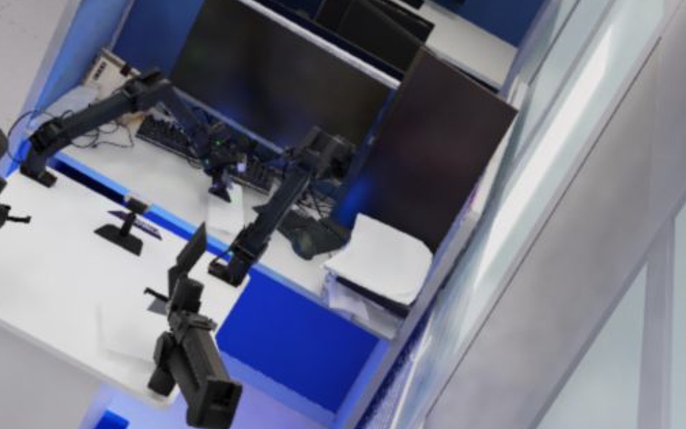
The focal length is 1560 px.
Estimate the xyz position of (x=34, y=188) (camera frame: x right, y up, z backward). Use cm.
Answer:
(-82.0, 6.9, -415.9)

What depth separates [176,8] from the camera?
4824 mm

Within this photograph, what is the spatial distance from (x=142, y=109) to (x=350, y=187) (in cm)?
77.6

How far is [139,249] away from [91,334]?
48.9 centimetres

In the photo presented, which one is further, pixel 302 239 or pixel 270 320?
pixel 270 320

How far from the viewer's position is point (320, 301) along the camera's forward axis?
4405mm

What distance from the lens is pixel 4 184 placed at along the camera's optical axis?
3.59 metres

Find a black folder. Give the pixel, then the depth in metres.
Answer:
(384, 301), 4.316 metres

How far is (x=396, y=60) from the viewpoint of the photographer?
5.91 meters

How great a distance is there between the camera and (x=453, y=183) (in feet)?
15.10

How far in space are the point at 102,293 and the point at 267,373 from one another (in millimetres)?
1448

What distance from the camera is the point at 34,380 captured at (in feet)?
12.27

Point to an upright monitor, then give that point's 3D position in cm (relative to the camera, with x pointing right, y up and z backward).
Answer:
(406, 188), at (18.9, 7.7, -467.1)

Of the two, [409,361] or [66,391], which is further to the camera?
[409,361]

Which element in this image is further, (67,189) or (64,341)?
(67,189)

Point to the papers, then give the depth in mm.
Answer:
[391,266], 4459 mm

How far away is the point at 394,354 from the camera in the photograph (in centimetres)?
442.5

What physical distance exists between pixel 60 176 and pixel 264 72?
28.97 inches

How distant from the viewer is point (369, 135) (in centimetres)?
483.8

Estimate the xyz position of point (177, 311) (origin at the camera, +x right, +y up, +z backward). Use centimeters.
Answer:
(-37.6, -22.0, -355.4)
